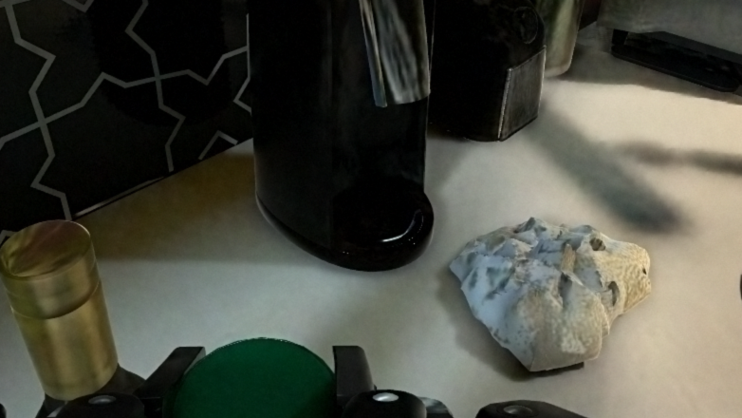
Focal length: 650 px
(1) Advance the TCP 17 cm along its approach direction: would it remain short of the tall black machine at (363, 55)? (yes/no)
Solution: Yes
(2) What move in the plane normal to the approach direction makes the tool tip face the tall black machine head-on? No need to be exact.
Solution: Shift it 4 cm right and 15 cm up.
